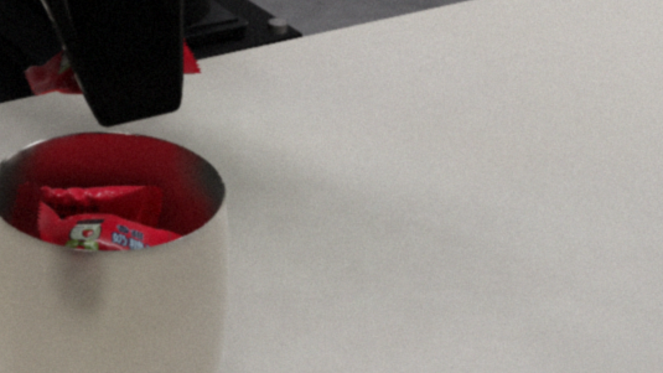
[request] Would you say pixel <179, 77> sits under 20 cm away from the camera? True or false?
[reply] False.
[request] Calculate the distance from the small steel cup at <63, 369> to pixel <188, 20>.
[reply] It's about 30.3 cm.
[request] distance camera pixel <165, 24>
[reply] 36.7 cm from the camera.
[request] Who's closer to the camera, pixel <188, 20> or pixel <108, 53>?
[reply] Pixel <108, 53>, it seems.
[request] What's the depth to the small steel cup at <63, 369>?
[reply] Around 40.1 cm.
